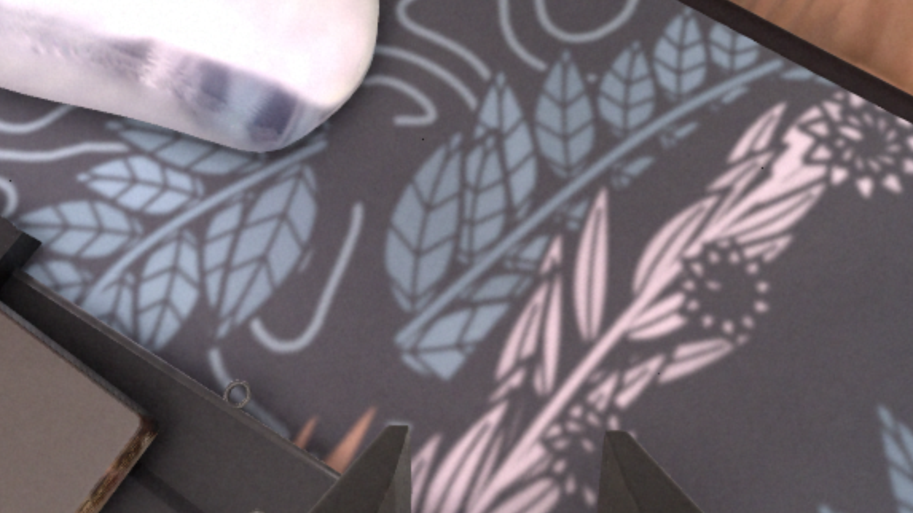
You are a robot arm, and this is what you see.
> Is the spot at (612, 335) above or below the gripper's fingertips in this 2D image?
The spot at (612, 335) appears above the gripper's fingertips in the 2D image.
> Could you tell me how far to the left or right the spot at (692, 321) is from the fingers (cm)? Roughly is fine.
Roughly 4 cm right for the spot at (692, 321).
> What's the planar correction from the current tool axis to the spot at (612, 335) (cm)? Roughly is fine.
Move the gripper 2 cm right and 2 cm down.
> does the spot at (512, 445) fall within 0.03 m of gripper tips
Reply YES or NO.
NO
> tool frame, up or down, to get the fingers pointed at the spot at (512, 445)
In gripper coordinates, pointing straight at the spot at (512, 445) requires the gripper to move down.
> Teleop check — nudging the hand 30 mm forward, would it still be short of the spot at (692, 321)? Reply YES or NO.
YES
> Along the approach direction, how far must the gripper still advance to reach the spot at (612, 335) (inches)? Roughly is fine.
2 in ahead.
